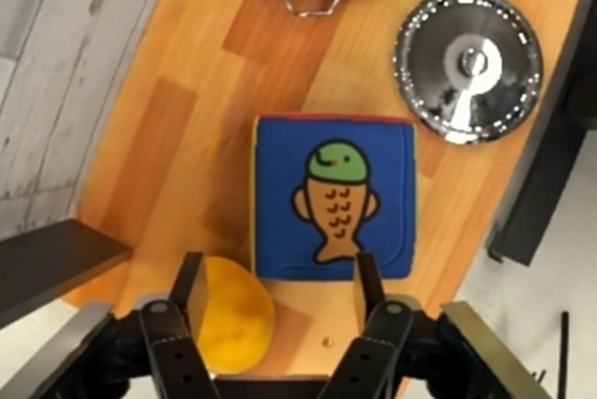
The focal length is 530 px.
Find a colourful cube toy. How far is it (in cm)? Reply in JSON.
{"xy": [327, 163], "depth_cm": 23.0}
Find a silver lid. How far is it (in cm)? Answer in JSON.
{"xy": [444, 58], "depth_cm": 30.3}
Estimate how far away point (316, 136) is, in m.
0.231
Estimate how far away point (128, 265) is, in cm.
32.7
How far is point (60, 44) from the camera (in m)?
0.227
